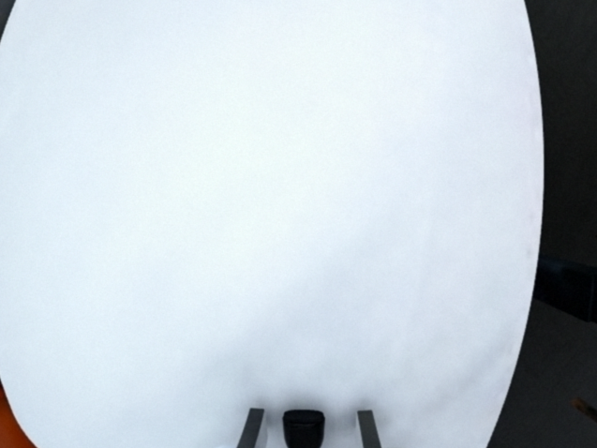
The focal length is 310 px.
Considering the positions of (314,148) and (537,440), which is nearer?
(314,148)

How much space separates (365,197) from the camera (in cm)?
12.5

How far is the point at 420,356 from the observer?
129 millimetres

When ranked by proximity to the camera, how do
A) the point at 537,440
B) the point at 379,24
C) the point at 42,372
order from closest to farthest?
the point at 379,24
the point at 42,372
the point at 537,440

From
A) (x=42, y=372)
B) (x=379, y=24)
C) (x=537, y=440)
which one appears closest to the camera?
(x=379, y=24)

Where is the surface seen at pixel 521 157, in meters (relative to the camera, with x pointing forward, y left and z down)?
(0.119, -0.106, -0.030)

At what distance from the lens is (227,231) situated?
129mm

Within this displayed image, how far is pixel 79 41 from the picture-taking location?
4.97 inches

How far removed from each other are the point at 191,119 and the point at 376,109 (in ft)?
0.262

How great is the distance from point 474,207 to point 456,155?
25 mm

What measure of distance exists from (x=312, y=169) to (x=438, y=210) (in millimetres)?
56

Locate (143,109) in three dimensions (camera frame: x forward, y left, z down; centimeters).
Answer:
(12.7, 7.3, -5.2)

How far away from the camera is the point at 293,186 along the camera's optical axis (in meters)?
0.126

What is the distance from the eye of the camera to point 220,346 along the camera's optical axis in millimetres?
134

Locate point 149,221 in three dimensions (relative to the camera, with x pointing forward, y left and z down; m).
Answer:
(0.131, 0.068, 0.000)

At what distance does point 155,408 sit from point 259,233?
0.117m

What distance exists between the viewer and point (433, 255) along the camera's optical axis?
4.94 inches

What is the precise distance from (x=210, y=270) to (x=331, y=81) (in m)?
0.096

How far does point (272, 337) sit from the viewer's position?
0.132m

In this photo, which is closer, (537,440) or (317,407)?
(317,407)

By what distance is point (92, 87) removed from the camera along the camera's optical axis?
12.8cm

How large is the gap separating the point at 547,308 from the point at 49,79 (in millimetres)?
1167
